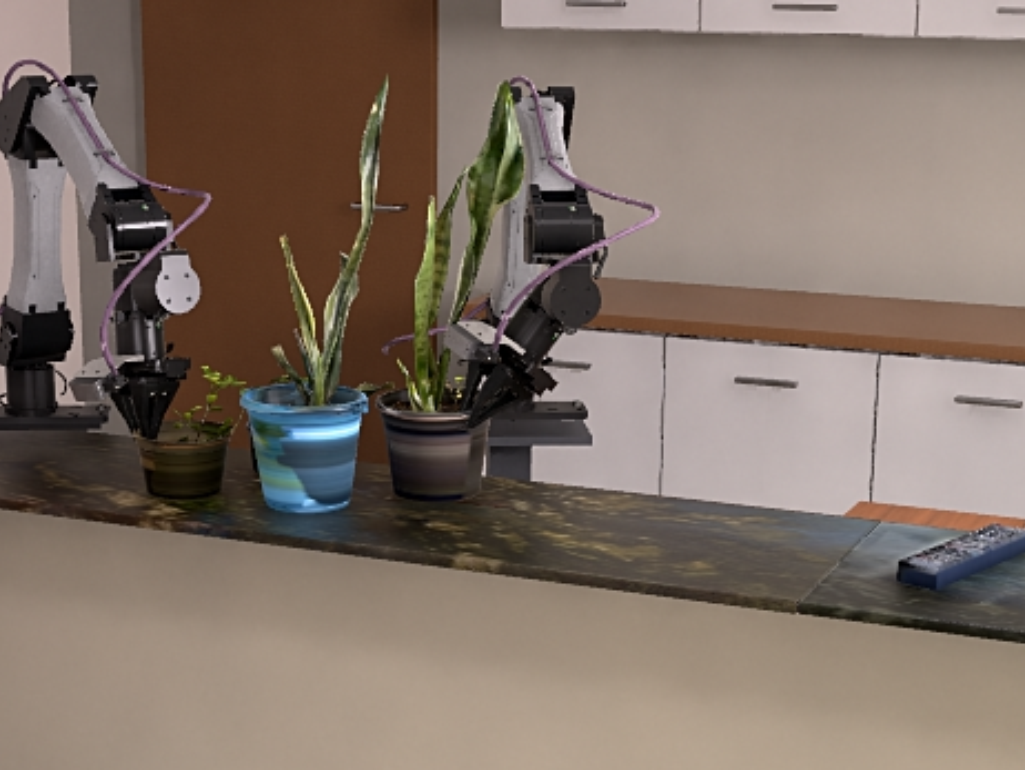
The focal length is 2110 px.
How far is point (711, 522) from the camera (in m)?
2.352
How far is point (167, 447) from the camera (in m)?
2.400
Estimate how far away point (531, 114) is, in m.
2.478
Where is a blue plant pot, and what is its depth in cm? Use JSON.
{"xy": [318, 447], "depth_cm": 234.4}
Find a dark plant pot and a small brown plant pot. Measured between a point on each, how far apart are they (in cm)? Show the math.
Dark plant pot: pixel (440, 431), depth ≈ 239.4 cm
Small brown plant pot: pixel (178, 442), depth ≈ 239.7 cm
Gap in the image plane ≈ 29.7 cm
Depth gap = 239.7 - 239.4 = 0.3 cm
Total distance = √(gap in the image plane² + depth gap²) = √(29.7² + 0.3²) = 29.7 cm
